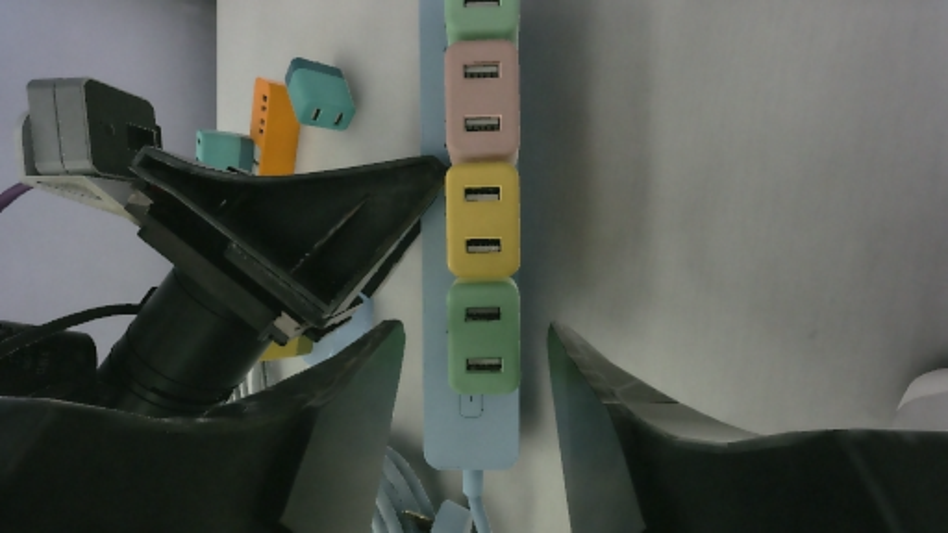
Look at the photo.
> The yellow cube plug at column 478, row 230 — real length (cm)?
Best guess, 4.0 cm.
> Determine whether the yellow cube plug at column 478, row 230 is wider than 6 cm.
No
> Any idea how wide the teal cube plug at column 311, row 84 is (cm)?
4.8 cm wide.
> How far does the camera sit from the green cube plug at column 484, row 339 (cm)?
Somewhere near 15.8 cm.
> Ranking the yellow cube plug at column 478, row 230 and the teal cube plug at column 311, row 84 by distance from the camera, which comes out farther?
The teal cube plug sits farther back.
